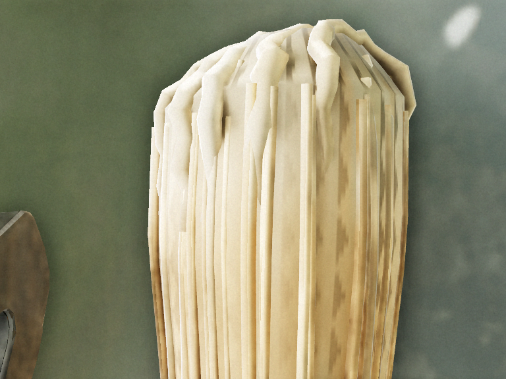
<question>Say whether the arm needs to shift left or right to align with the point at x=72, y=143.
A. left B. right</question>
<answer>A</answer>
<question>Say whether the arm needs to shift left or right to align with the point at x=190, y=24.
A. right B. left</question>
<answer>B</answer>
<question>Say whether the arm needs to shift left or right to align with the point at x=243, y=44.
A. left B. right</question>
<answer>A</answer>
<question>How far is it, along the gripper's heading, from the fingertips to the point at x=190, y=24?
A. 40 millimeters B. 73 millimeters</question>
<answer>A</answer>
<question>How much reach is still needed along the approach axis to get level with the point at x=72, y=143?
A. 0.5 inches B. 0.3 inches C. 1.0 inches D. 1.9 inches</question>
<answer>C</answer>
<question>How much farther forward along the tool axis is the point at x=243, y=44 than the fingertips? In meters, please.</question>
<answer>0.011 meters</answer>
